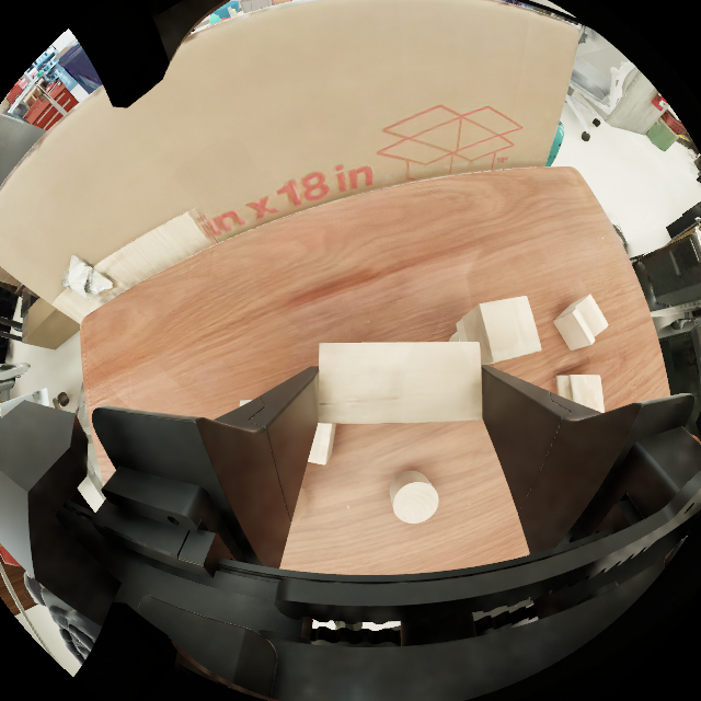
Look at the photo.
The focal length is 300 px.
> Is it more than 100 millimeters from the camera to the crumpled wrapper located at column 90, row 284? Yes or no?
yes
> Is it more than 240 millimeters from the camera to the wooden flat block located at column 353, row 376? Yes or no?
no
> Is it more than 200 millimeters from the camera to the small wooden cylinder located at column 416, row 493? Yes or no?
no
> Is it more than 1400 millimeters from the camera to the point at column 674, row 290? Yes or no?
no
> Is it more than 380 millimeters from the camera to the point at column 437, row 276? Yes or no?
no
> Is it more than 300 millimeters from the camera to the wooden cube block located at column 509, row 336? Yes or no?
no
